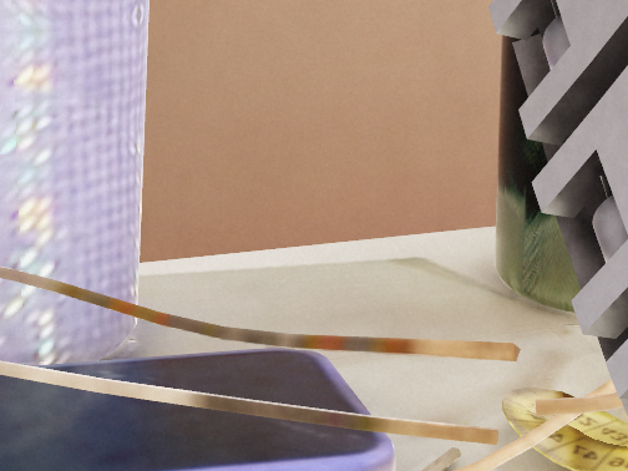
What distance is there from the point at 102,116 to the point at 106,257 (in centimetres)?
4.0

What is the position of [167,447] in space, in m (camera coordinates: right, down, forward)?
(-0.033, 0.049, 0.416)

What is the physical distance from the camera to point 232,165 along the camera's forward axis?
1.343 meters

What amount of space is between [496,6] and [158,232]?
106.8 centimetres

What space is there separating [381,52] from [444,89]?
0.199 ft

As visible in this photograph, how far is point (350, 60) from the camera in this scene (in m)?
1.357

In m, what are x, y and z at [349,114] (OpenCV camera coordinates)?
(0.027, -0.091, 1.367)

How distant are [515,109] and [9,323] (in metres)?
0.169

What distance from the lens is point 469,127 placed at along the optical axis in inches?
55.42

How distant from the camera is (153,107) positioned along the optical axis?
4.294 ft

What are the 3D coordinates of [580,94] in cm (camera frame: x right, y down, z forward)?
(3.7, -2.0, 25.7)

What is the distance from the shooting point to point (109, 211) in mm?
490

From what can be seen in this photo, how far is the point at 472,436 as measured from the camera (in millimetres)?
326

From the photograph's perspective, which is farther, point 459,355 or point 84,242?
point 84,242

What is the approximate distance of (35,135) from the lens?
0.469 metres

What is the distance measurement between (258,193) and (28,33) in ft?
2.944

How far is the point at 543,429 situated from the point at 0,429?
13.1cm

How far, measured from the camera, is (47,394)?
0.449m

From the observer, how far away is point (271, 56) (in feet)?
4.371
